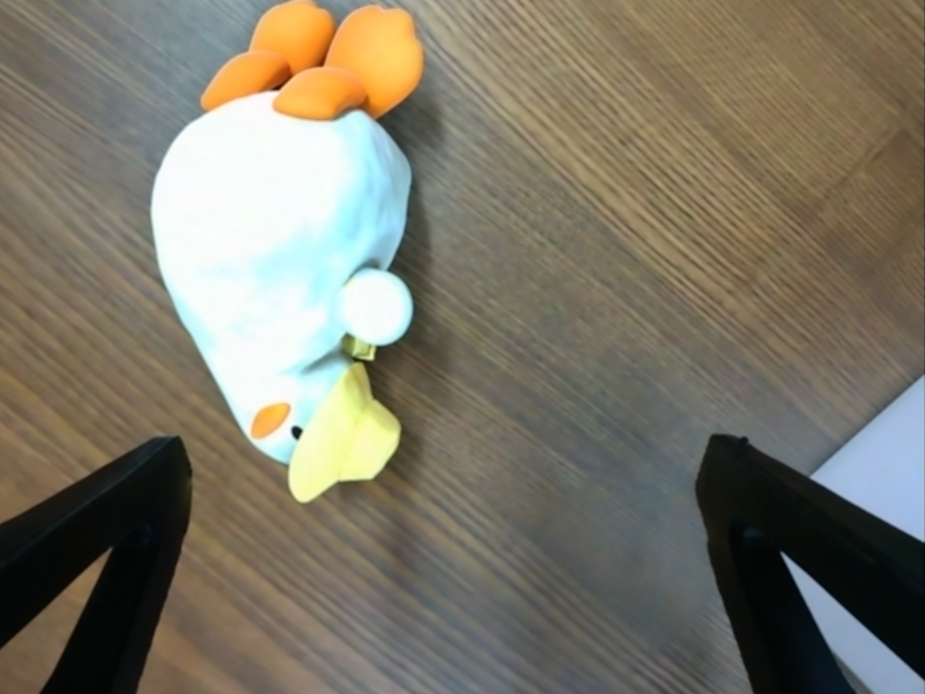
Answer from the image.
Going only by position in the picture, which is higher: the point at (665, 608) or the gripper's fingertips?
In the picture, the gripper's fingertips appear higher than the point at (665, 608).
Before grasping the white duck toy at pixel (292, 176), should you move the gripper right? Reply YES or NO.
NO
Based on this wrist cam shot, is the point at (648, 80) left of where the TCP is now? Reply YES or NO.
NO
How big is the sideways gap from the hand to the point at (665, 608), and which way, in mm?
105 mm right, more or less.
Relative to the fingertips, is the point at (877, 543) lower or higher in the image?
In the image, the point at (877, 543) appears lower than the fingertips.
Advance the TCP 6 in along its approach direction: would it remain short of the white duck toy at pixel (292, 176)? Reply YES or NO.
NO
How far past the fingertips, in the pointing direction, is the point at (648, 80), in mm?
About 153 mm, forward only.
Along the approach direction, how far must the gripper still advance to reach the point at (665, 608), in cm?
It's 7.8 cm.
